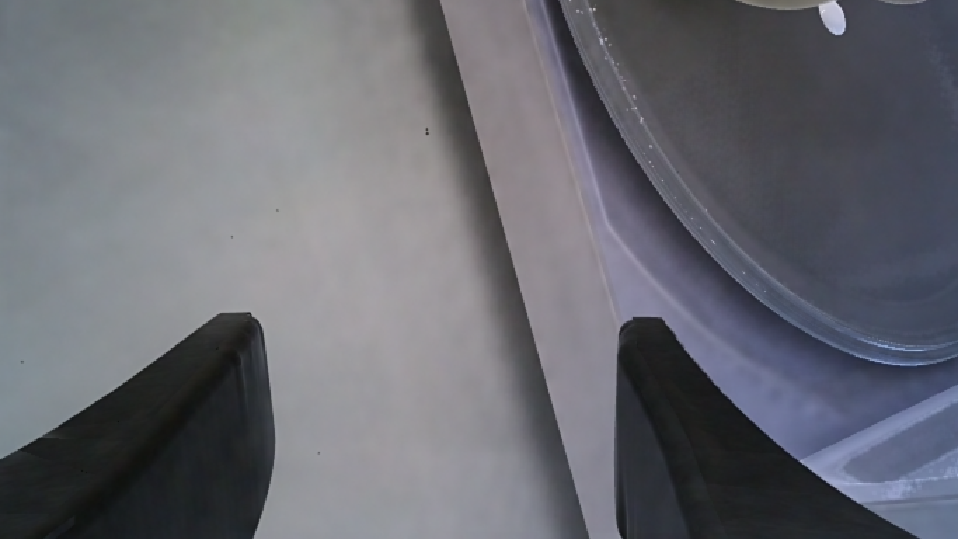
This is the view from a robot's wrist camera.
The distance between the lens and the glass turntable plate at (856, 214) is 0.33 m.
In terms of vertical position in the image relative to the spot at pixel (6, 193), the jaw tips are further down.
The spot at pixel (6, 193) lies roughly 0.14 m from the fingertips.
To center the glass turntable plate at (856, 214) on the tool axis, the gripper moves 0.11 m to the right and 0.06 m down.
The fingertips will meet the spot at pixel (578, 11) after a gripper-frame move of 0.02 m to the right, 0.01 m up and 0.15 m forward.
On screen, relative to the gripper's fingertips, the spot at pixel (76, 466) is lower.
